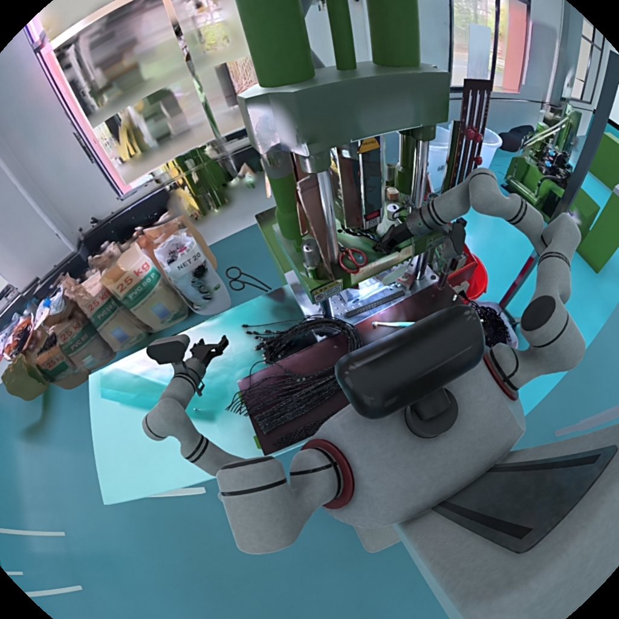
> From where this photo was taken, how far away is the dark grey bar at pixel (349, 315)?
88.4 cm
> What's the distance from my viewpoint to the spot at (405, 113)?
39.3 cm
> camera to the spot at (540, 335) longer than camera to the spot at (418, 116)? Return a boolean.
false
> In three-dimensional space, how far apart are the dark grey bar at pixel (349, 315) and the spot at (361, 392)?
63.7 cm
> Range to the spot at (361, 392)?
25.4 cm
